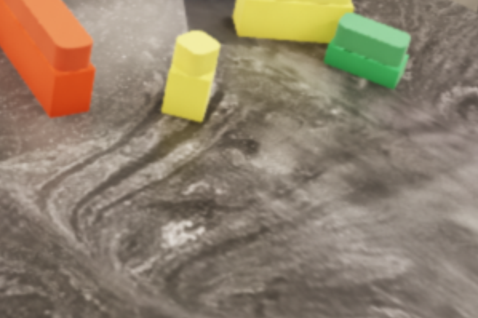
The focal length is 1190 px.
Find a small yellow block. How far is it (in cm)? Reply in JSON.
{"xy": [187, 88], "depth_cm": 88.3}
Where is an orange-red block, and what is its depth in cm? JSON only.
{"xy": [39, 24], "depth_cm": 86.1}
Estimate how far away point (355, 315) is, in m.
0.75
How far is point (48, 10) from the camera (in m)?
0.88
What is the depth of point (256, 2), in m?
1.00
